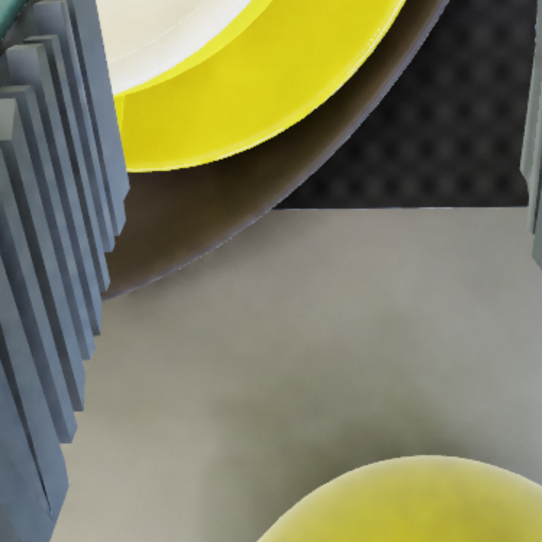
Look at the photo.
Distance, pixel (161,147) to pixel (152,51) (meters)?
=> approx 0.056 m
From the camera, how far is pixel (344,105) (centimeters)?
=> Depth: 17.3 cm.
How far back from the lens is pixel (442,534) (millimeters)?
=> Roughly 131 mm from the viewpoint.
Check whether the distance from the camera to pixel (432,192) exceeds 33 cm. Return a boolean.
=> False
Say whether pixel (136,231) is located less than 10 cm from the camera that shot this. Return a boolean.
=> False
